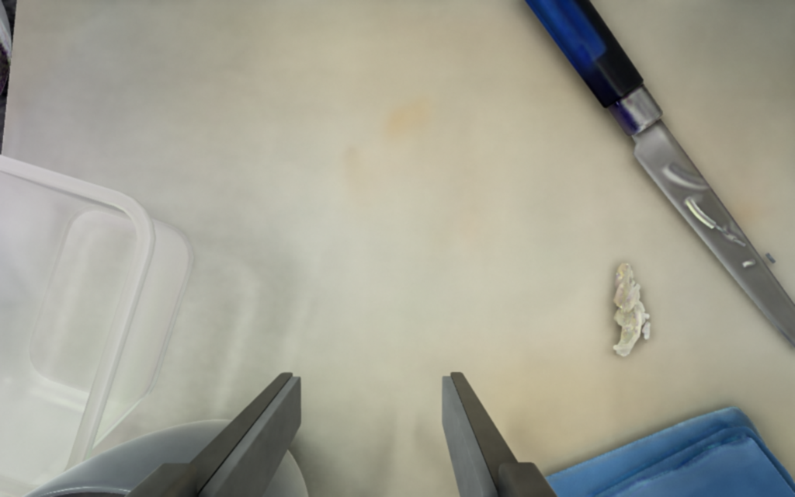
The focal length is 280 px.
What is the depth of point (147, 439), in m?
0.132
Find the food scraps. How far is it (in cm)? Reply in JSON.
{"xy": [630, 320], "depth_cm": 17.8}
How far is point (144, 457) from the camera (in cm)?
11.7
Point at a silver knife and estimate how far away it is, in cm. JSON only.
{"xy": [638, 118], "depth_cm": 17.4}
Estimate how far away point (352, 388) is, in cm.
18.8
